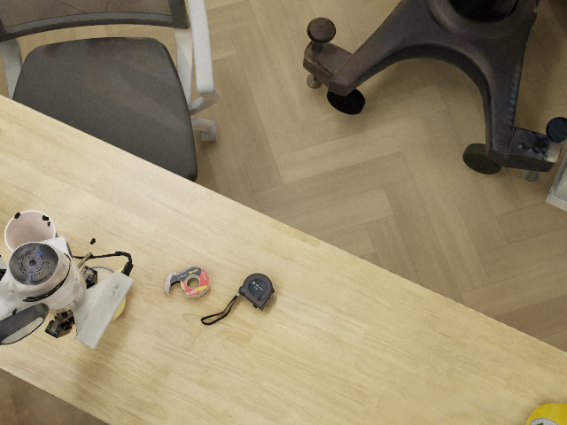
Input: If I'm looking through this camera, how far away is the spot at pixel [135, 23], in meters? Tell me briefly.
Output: 2.16 metres from the camera.
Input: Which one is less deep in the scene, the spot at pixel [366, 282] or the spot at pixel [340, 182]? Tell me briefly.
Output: The spot at pixel [366, 282], it seems.
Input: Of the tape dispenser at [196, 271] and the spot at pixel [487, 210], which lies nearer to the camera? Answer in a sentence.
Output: It's the tape dispenser at [196, 271].
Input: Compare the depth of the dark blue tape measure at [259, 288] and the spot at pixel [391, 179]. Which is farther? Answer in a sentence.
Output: The more distant is the spot at pixel [391, 179].
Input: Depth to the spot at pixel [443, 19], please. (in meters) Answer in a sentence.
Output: It's roughly 2.45 metres from the lens.
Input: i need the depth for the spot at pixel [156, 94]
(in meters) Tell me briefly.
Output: Approximately 2.12 metres.
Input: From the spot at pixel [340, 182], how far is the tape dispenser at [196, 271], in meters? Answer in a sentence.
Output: It comes to 0.93 metres.
